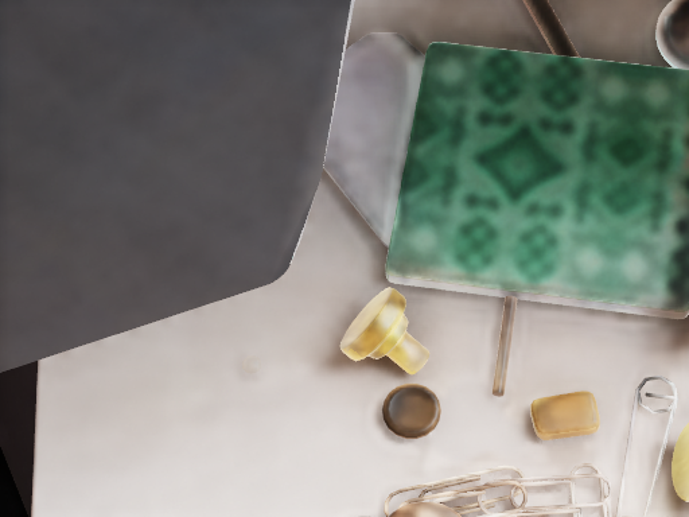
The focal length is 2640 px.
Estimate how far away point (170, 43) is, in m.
0.27
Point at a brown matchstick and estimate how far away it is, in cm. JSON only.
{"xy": [506, 317], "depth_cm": 57.6}
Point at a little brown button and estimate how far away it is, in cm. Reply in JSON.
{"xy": [403, 412], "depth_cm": 56.8}
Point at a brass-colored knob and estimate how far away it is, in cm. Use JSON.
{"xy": [381, 325], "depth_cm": 56.1}
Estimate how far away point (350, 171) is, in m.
0.59
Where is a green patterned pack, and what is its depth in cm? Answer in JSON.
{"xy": [526, 146], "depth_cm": 58.7}
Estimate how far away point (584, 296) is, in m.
0.57
